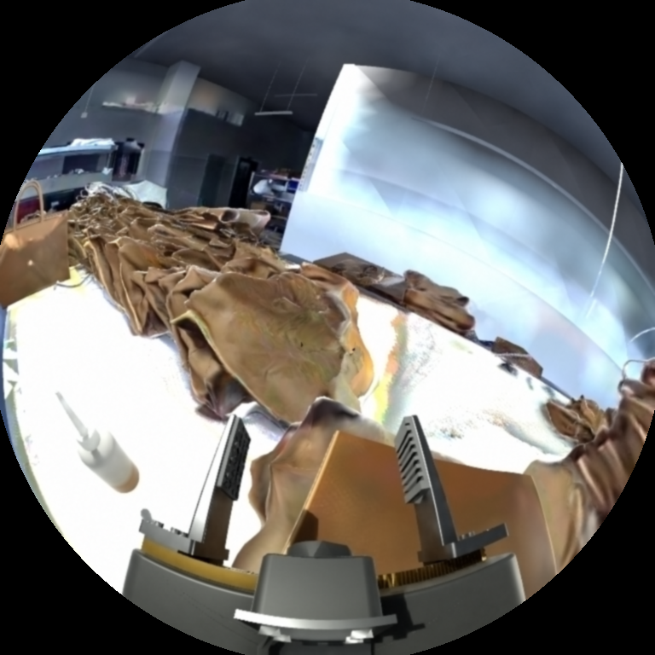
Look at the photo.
Please compare the spot at (103, 466) and the spot at (260, 323) and say which is nearer to the camera.
the spot at (103, 466)
How far would I have to move to get from the squeeze bottle at (112, 455) to the spot at (328, 480) in a straight line?
234 mm
Estimate the camera's range to the squeeze bottle at (112, 455).
146 mm
Is it the case that the spot at (331, 445) lies farther from the camera than the spot at (328, 480)?
yep
